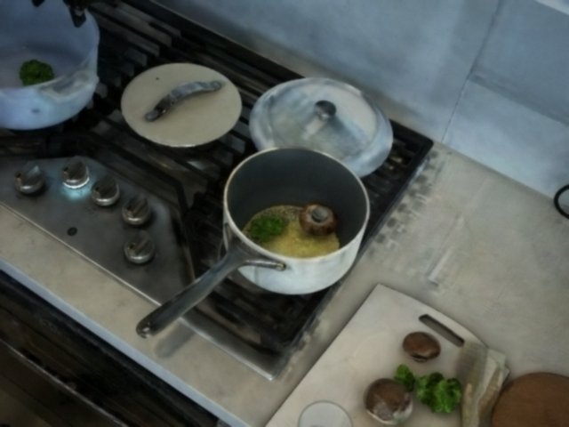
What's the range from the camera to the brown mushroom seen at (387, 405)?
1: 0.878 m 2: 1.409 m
1

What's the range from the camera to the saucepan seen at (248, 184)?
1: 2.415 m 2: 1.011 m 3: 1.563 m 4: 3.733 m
2

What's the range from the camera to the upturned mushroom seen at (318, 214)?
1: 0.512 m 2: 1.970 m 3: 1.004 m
3

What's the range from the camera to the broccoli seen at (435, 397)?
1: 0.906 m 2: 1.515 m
1

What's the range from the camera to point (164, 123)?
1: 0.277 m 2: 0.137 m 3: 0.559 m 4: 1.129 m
4

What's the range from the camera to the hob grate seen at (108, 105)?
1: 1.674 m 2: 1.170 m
2

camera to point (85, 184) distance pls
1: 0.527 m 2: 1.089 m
2

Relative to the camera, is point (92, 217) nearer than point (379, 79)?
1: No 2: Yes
2

